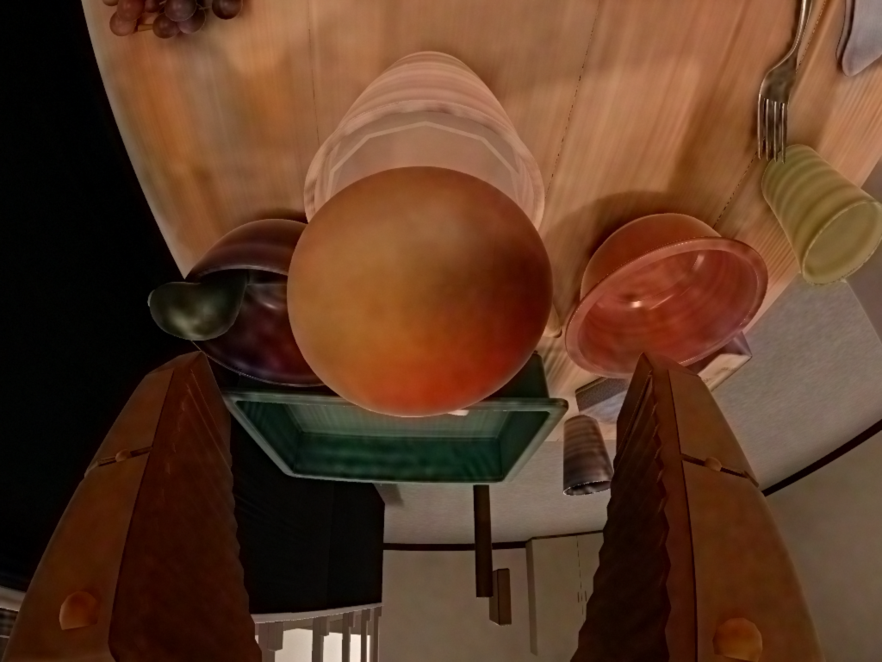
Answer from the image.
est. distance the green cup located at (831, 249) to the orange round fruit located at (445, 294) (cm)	32.3
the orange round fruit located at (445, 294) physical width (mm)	67
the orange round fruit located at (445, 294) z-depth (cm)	8.7
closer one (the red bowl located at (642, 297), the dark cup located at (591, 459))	red bowl
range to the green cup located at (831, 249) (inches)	8.3
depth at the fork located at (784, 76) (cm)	16.4
